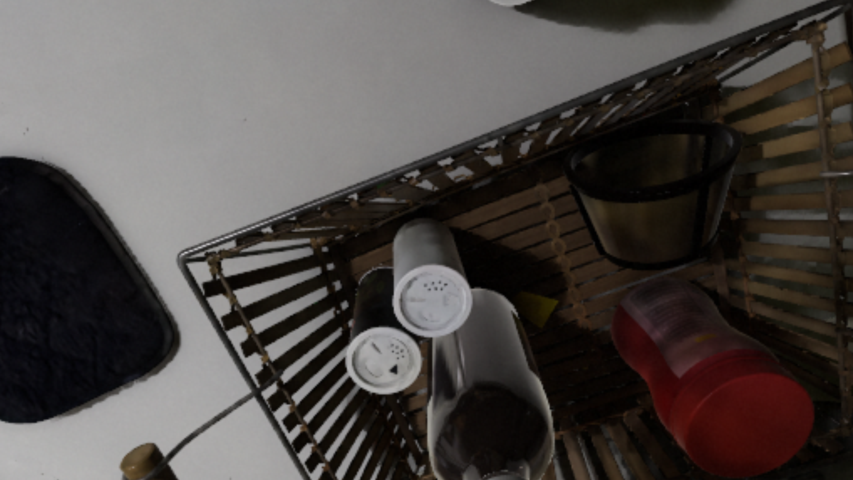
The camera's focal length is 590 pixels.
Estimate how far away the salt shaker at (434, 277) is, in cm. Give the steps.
Actual size ~ 3.8 cm
Endpoints: (394, 277), (465, 277)
Size in pixels = 465 - 394 = 71 px
Distance from the camera = focal length * actual size / size in pixels = 590 * 3.8 / 71 = 31.6 cm
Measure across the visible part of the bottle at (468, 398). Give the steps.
Actual size ~ 6.1 cm
Endpoints: (425, 409), (541, 380)
Size in pixels = sqrt((541 - 425)**2 + (409 - 380)**2) = 120 px
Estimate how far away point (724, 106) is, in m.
0.33
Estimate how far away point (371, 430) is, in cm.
40.6
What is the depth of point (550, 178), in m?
0.38
